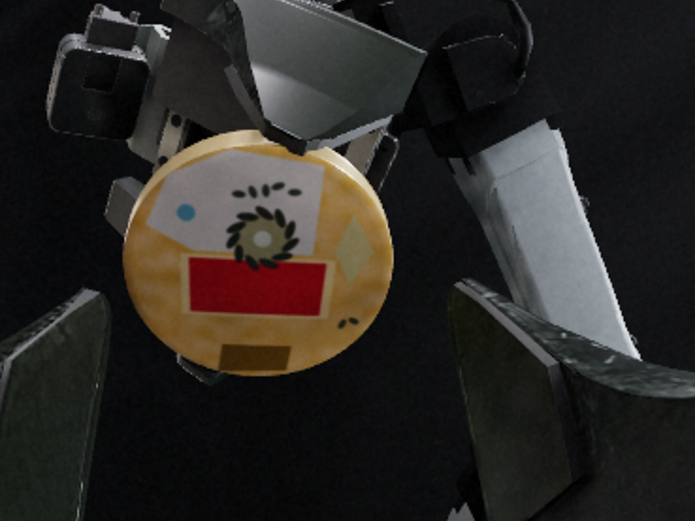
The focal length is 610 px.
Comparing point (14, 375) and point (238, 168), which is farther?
point (238, 168)

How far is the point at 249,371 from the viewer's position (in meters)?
0.17

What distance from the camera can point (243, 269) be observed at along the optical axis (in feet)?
0.49

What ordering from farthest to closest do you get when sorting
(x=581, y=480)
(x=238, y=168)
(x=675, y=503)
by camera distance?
(x=238, y=168) → (x=581, y=480) → (x=675, y=503)

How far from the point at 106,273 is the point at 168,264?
2.803 feet

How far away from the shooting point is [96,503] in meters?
0.99

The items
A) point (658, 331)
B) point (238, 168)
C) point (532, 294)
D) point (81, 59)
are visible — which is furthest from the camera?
point (658, 331)

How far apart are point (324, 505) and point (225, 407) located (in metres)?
0.23

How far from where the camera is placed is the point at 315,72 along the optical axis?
16.5cm

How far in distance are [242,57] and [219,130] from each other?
6.8 centimetres

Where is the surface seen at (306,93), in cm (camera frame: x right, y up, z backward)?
(-1.0, 4.4, -15.5)

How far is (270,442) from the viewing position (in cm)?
98.1

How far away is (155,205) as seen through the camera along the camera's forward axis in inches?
5.45

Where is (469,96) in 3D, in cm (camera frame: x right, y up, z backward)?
(5.9, 7.7, -27.9)

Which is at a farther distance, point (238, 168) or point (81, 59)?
point (81, 59)

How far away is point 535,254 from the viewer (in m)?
0.32

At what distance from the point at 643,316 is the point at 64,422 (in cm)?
99.4

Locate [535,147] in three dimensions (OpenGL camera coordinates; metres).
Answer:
(0.098, 0.057, -0.303)

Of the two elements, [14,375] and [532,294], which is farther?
[532,294]

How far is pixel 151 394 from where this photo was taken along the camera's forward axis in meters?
0.94

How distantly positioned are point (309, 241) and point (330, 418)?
2.857 feet

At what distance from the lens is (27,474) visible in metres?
0.09

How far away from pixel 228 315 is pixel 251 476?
89.7 centimetres
